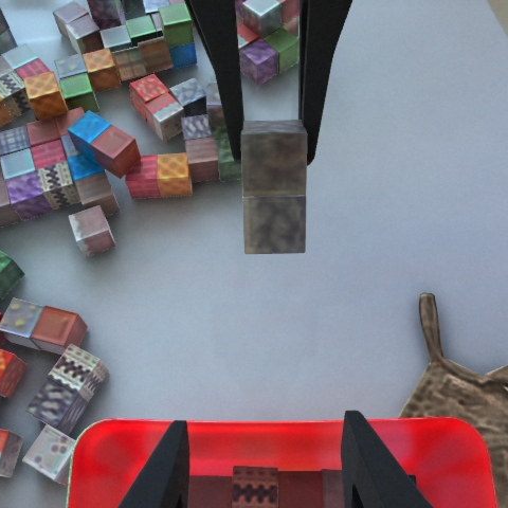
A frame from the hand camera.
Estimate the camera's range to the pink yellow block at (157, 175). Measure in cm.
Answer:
36 cm
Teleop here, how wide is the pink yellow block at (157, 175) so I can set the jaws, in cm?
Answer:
3 cm
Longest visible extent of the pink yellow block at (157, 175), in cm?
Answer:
4 cm
